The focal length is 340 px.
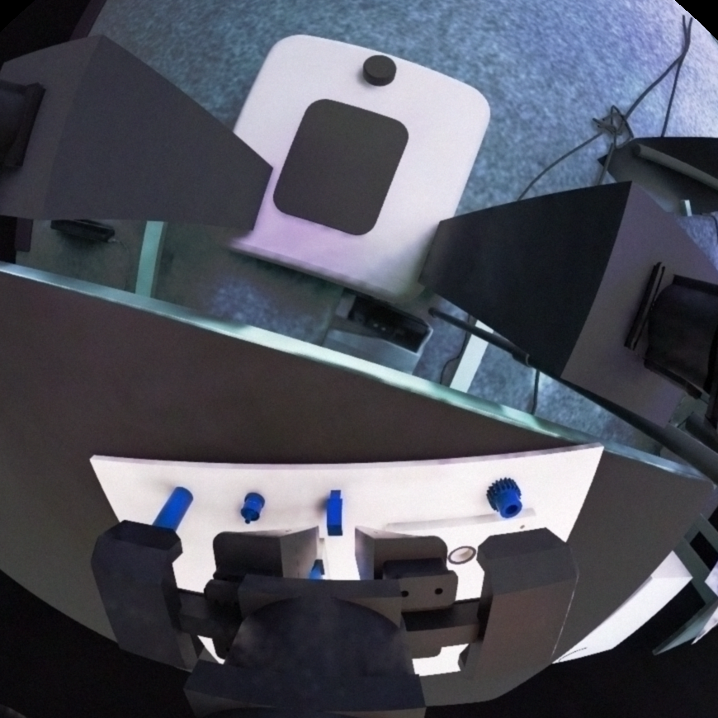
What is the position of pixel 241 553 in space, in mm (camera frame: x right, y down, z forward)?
(-46, 76, 114)

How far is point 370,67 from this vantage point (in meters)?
0.522

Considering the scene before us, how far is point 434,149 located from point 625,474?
664 millimetres

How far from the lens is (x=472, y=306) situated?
370 mm

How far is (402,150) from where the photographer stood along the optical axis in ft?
2.002

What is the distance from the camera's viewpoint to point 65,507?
0.227 meters

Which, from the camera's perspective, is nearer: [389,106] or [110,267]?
[389,106]

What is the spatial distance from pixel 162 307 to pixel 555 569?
233mm

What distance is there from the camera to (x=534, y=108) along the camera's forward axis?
0.746 m

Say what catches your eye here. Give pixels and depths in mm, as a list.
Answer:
- blue toothed cylinder [503, 498]: 190 mm

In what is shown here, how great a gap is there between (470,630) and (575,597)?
34.0 cm

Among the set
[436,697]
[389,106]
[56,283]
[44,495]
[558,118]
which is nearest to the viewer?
[56,283]

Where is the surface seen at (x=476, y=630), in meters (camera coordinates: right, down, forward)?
(0.042, 0.094, 0.089)

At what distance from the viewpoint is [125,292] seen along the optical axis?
0.189 metres

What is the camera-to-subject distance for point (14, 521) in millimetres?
246

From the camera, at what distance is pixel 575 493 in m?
0.210

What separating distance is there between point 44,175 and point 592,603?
69.2 cm

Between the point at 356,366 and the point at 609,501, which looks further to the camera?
the point at 609,501
